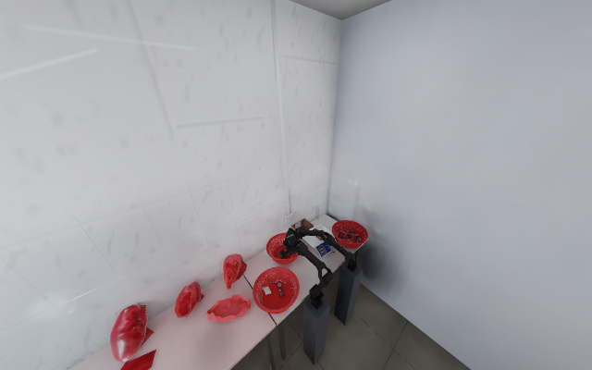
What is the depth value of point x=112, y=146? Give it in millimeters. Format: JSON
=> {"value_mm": 849}
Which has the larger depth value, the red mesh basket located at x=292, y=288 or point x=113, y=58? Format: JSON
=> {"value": "red mesh basket located at x=292, y=288"}
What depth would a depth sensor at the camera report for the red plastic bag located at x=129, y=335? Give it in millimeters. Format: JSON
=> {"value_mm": 1029}
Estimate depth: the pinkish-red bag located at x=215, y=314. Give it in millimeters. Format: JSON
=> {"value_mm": 1262}
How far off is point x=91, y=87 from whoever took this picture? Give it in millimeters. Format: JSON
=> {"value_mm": 749}
